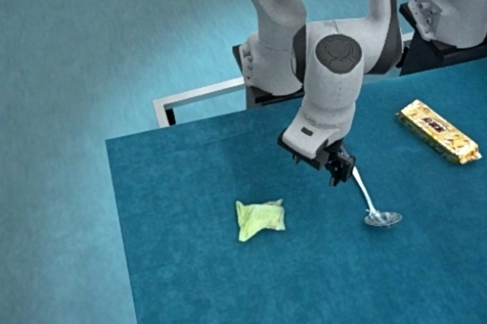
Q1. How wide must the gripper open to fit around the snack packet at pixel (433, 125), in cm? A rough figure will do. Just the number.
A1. 7

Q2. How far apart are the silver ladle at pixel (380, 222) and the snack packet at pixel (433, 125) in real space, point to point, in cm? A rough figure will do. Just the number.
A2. 27

